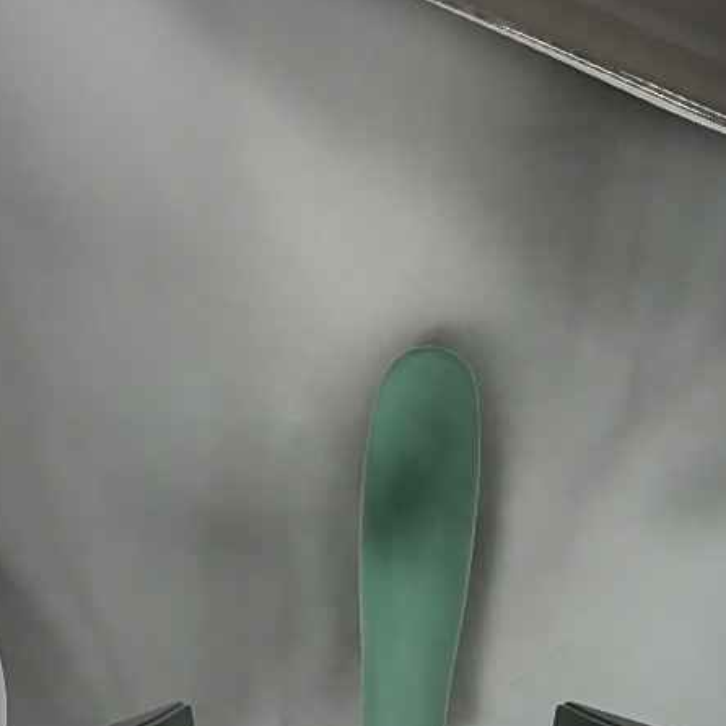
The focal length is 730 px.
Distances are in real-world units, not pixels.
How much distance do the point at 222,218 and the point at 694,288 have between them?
88 mm

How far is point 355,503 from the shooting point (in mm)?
170

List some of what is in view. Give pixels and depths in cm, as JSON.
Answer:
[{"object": "whisk", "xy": [430, 521], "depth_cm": 14.1}]

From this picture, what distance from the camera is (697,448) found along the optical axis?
147 mm

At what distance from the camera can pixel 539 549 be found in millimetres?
166

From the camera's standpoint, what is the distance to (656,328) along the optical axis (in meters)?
0.14

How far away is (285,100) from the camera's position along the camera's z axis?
131mm

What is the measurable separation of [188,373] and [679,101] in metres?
0.11

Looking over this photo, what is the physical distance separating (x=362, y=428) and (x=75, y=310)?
6.7 cm

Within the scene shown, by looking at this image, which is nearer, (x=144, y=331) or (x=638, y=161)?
(x=638, y=161)

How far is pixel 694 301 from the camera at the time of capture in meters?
0.13

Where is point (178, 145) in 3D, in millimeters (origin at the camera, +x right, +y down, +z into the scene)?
(-34, -40, 139)

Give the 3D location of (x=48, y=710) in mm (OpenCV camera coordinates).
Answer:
(-105, 116, 235)

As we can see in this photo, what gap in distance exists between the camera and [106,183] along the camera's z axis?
5.70 inches

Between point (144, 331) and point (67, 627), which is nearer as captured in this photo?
point (144, 331)

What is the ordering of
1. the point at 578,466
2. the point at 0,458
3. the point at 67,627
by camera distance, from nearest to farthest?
the point at 578,466, the point at 0,458, the point at 67,627

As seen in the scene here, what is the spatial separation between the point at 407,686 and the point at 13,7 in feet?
0.51

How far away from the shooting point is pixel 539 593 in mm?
173
